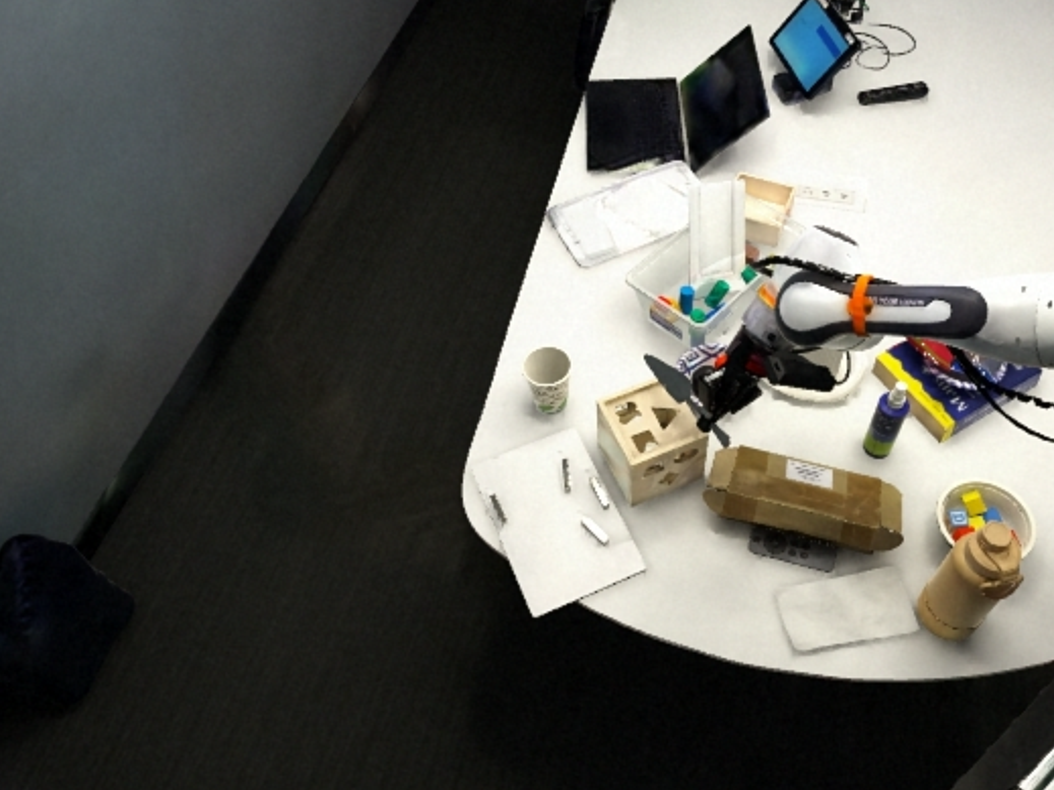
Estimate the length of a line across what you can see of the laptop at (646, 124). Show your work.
Actual size ≈ 23.2 cm
Edge pixels: (585, 127), (681, 123)
Size in pixels = √((681 - 585)² + (127 - 123)²) = 96 px
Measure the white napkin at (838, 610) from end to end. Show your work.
Actual size ≈ 20.3 cm
Edge pixels: (784, 621), (907, 598)
Size in pixels = √((907 - 784)² + (621 - 598)²) = 125 px
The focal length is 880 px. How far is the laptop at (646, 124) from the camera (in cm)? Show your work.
Distance = focal length · actual size / size in pixels = 880 · 23.2 / 96 = 212.7 cm
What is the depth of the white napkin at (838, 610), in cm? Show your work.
Distance = focal length · actual size / size in pixels = 880 · 20.3 / 125 = 142.9 cm
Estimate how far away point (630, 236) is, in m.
1.903
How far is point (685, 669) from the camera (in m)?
2.122
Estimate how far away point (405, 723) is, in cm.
205.9
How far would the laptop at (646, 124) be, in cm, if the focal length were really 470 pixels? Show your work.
Distance = focal length · actual size / size in pixels = 470 · 23.2 / 96 = 113.6 cm
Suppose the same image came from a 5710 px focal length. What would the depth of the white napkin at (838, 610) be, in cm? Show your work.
Distance = focal length · actual size / size in pixels = 5710 · 20.3 / 125 = 927.3 cm
